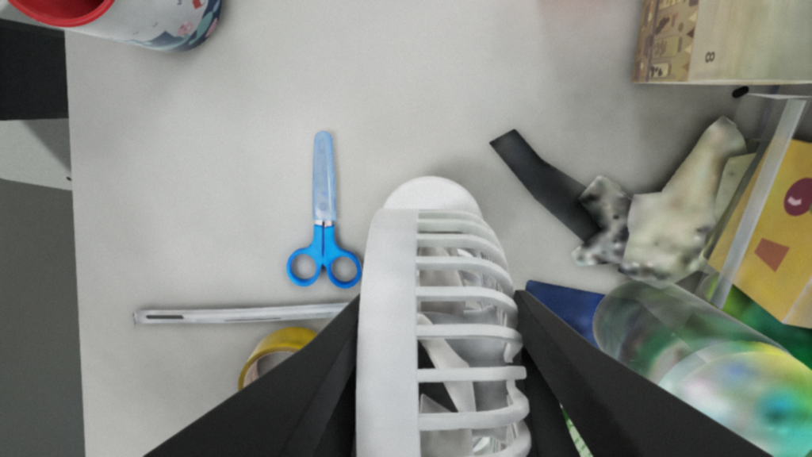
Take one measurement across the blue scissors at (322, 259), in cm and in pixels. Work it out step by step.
Actual size ~ 5.0 cm
Opposite edges: (305, 247), (355, 283)
Size in the image = sqrt((355 - 305)**2 + (283 - 247)**2) = 62 px
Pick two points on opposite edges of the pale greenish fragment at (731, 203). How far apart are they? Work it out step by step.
Actual size ~ 13.5 cm
Opposite edges: (692, 295), (779, 94)
Size in the image = sqrt((779 - 692)**2 + (295 - 94)**2) = 219 px
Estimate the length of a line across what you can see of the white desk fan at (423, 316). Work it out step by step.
Actual size ~ 3.9 cm
Opposite edges: (358, 316), (518, 316)
Size in the image = 518 - 358 = 160 px
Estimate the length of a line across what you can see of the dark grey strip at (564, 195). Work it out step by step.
Actual size ~ 10.6 cm
Opposite edges: (498, 137), (601, 228)
Size in the image = sqrt((601 - 498)**2 + (228 - 137)**2) = 137 px
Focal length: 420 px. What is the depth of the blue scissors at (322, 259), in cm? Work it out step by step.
Depth = focal length * actual size / size in the image = 420 * 5.0 / 62 = 33.9 cm
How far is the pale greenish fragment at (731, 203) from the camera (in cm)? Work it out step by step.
Depth = focal length * actual size / size in the image = 420 * 13.5 / 219 = 25.9 cm
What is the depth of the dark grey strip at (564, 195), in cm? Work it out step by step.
Depth = focal length * actual size / size in the image = 420 * 10.6 / 137 = 32.5 cm
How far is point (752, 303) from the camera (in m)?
0.283
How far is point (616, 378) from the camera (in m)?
0.065
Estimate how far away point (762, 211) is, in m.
0.259
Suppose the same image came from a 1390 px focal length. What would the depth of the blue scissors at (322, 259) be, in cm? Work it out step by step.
Depth = focal length * actual size / size in the image = 1390 * 5.0 / 62 = 112.1 cm
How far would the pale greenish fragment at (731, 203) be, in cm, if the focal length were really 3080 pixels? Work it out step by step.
Depth = focal length * actual size / size in the image = 3080 * 13.5 / 219 = 189.9 cm
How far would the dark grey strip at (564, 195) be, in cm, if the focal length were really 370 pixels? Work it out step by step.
Depth = focal length * actual size / size in the image = 370 * 10.6 / 137 = 28.6 cm
